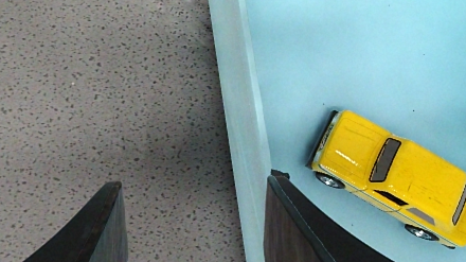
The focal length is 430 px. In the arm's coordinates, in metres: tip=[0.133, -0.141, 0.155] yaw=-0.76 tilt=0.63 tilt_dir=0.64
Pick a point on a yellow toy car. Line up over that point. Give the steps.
Yellow toy car: at (389, 167)
Spot straight below the gripper: (163, 208)
Gap right in the image ≈ 0.124 m
Gap up in the image ≈ 0.020 m
Image right, in the arm's axes = (cos(yaw), sin(yaw)) = (cos(-0.76), sin(-0.76)) = (0.725, -0.689)
Image up, in the arm's axes = (-sin(yaw), cos(yaw)) = (0.689, 0.725)
Move = gap right × image right + gap up × image up = 0.124 × (0.725, -0.689) + 0.020 × (0.689, 0.725) = (0.104, -0.071) m
New position = tip + move = (0.133, -0.141) + (0.104, -0.071) = (0.237, -0.212) m
Distance to move = √(0.104² + (-0.071)²) = 0.126 m
Lined up to begin with (within 0.02 m)? 0.126 ≥ 0.02, so no
